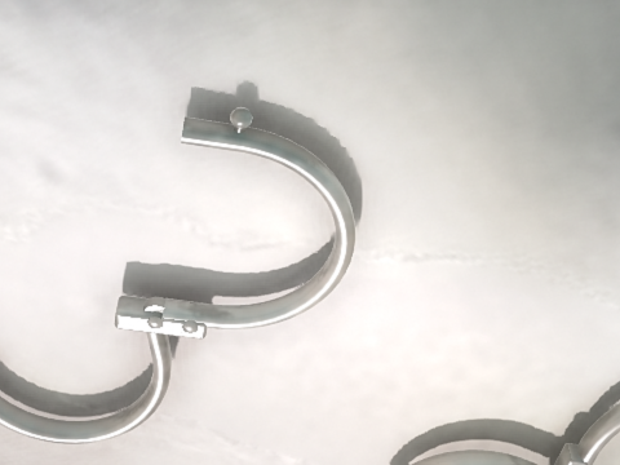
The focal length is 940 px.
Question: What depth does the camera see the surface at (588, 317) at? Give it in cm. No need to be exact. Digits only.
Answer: 17

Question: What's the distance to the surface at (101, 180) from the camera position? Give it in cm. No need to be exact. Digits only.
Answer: 15

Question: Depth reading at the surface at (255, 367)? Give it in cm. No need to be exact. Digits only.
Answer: 18

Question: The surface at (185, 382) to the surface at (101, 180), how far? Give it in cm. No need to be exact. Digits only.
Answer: 5

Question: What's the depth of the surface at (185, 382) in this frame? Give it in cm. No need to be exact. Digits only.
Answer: 18

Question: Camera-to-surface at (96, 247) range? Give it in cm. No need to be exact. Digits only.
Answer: 16

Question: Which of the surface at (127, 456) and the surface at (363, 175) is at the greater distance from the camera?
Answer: surface at (127, 456)

